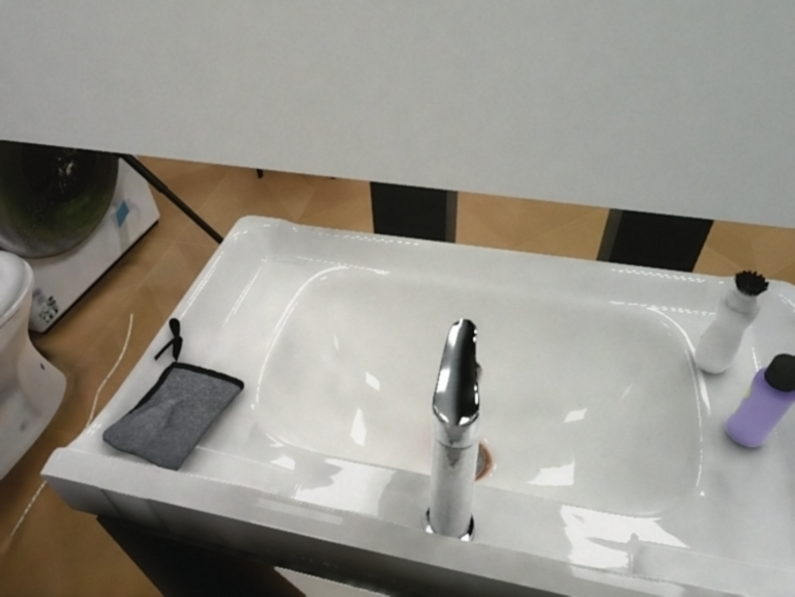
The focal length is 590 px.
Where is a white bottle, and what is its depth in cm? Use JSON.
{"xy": [735, 305], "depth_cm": 65.2}
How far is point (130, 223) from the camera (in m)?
2.09
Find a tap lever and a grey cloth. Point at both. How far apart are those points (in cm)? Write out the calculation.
Tap lever: at (463, 395), depth: about 48.4 cm
Grey cloth: at (167, 436), depth: about 63.7 cm
Offset across the image: about 31.0 cm
Depth offset = 63.7 - 48.4 = 15.3 cm
Straight-line distance = sqrt(offset across the image^2 + depth offset^2) = sqrt(31.0^2 + 15.3^2) = 34.6 cm
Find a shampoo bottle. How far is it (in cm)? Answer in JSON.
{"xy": [758, 427], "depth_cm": 63.0}
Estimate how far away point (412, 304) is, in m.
0.88
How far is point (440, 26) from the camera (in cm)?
18.3
